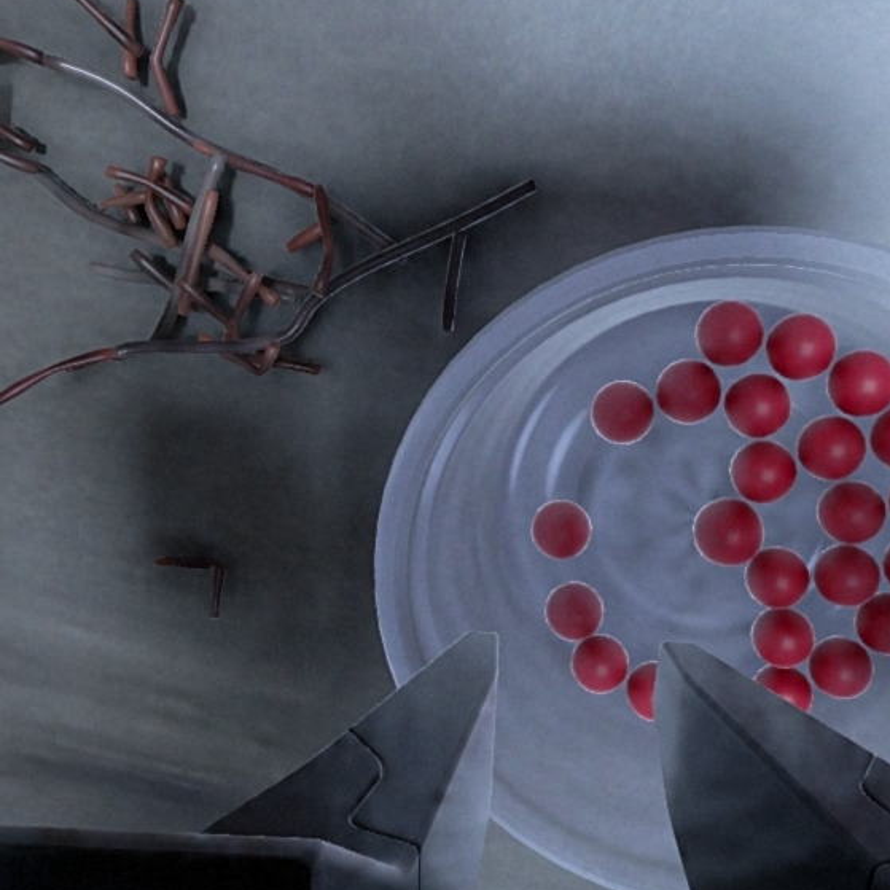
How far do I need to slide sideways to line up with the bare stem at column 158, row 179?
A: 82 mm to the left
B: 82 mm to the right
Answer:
A
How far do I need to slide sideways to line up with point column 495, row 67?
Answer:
12 mm to the left
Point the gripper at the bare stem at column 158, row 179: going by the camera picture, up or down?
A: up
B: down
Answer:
A
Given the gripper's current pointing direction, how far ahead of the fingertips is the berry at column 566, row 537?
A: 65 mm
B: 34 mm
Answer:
A
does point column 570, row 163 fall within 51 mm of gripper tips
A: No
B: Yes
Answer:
A
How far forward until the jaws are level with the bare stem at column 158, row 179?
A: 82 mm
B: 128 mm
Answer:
A
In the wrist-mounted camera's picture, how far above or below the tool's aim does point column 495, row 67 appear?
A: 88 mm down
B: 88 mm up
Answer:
B
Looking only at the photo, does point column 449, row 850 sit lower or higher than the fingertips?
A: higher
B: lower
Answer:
B
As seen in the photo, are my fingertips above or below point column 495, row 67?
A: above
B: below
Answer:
B
